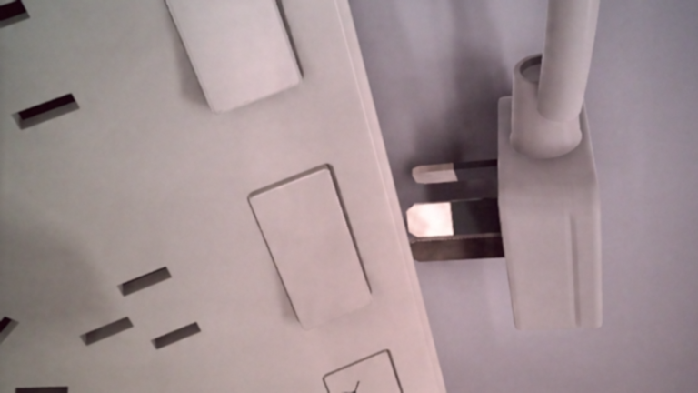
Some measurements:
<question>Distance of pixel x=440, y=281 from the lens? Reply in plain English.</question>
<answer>0.165 meters.</answer>
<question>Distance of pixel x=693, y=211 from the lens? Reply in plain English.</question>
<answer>0.177 meters.</answer>
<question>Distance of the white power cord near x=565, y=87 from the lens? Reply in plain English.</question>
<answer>0.105 meters.</answer>
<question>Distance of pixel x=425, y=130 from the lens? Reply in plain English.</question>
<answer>0.141 meters.</answer>
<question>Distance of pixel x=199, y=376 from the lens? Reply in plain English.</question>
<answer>0.120 meters.</answer>
